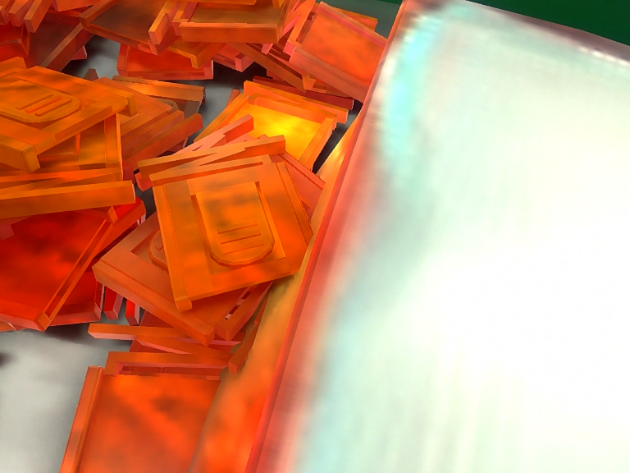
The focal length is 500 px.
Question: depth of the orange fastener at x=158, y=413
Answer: 9.5cm

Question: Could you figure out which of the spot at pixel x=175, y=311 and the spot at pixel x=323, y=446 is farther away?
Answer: the spot at pixel x=175, y=311

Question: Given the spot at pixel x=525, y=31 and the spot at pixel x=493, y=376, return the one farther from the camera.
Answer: the spot at pixel x=525, y=31

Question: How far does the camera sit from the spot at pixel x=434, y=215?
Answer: 8.8cm

